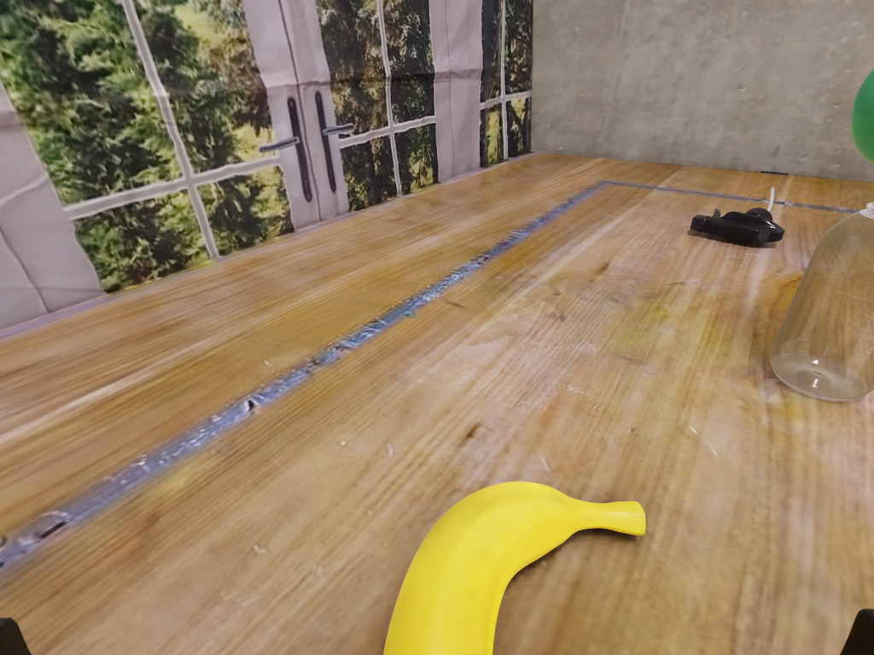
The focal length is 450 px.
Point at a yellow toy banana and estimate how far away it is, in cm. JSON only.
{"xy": [468, 604], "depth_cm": 15.6}
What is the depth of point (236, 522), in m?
0.223
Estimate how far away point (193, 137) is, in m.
0.474
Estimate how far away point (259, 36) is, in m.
0.500
